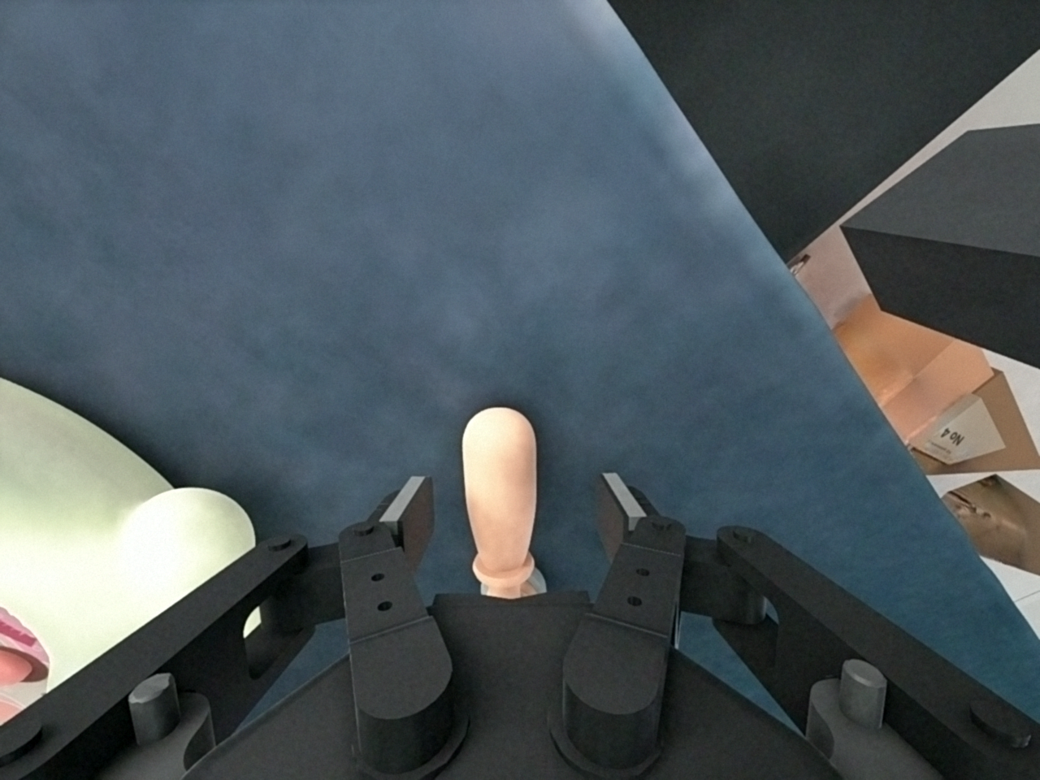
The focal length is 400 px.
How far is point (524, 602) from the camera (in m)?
0.079
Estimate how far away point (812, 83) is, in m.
0.568
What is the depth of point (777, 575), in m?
0.083
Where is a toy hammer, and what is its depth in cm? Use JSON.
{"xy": [503, 491], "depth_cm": 14.5}
